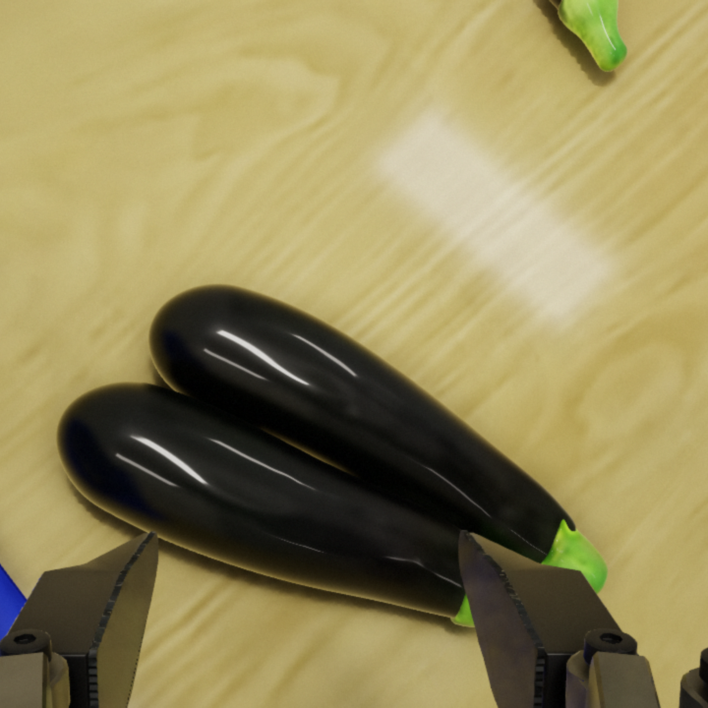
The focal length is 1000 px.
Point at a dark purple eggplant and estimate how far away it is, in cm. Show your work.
Pixel: (243, 512)
Edges: (246, 570), (298, 448)
Span in pixels = √((298 − 246)² + (570 − 448)²) = 133 px
Real span ≈ 3.9 cm
Distance from the camera = focal length × real span ÷ span in pixels = 1000 × 3.9 ÷ 133 = 29.3 cm
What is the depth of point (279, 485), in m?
0.288
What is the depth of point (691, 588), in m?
0.341
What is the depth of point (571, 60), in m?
0.426
